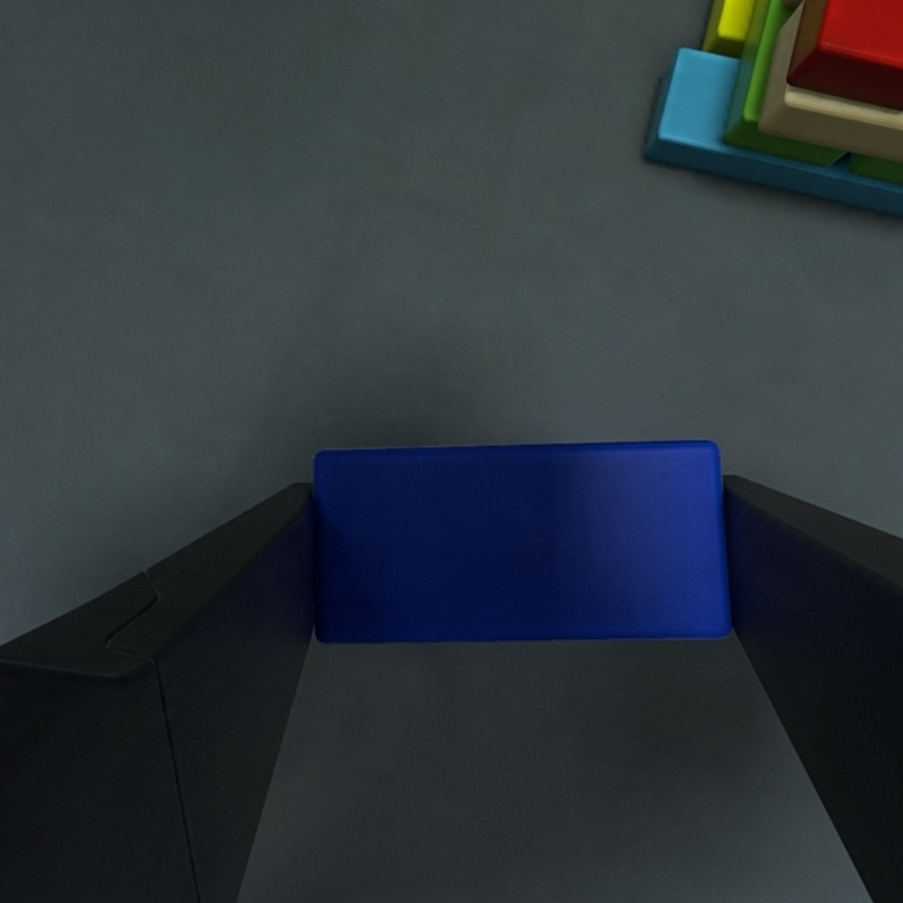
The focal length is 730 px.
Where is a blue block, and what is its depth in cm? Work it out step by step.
Location: (426, 511)
Opposite edges: (313, 545), (726, 539)
Apparent size = √((726 − 313)² + (545 − 539)²) = 413 px
True size ≈ 5.5 cm
Depth = focal length × true size / apparent size = 730 × 5.5 / 413 = 9.7 cm
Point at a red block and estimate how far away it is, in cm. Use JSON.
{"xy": [878, 4], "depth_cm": 14.3}
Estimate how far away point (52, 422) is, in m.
0.21
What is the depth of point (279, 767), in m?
0.20
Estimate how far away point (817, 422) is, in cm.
19.8
